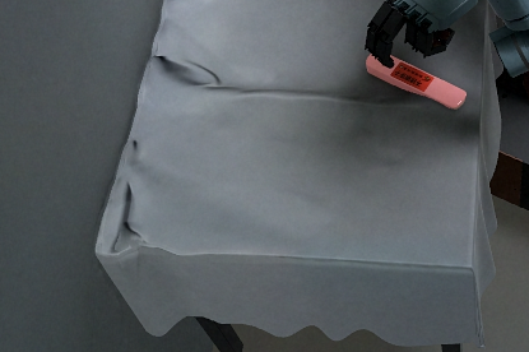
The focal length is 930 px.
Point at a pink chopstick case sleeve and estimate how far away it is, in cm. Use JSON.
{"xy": [444, 93], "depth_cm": 160.7}
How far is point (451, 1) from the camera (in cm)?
147.7
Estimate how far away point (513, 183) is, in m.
2.171
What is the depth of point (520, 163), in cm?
207.9
